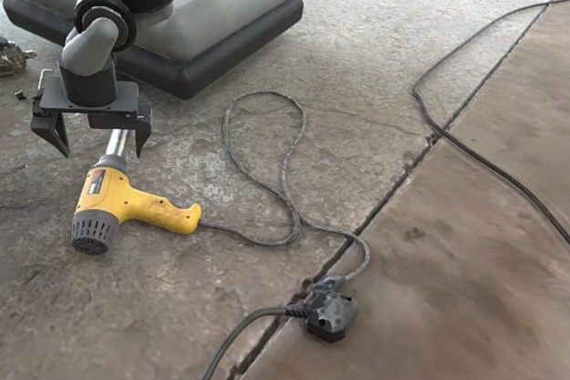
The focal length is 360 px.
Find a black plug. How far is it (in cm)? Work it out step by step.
Position in the image: (326, 323)
Opposite edges: (312, 293), (346, 335)
Apparent size = √((346 - 312)² + (335 - 293)²) = 54 px
Actual size ≈ 7.2 cm
Depth = focal length · actual size / apparent size = 360 · 7.2 / 54 = 48.0 cm
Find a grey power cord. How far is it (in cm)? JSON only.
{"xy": [291, 205], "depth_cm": 58.8}
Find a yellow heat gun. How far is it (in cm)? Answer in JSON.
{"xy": [109, 200], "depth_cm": 50.7}
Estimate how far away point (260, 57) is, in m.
0.911
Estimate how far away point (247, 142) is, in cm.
69.6
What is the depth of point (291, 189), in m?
0.628
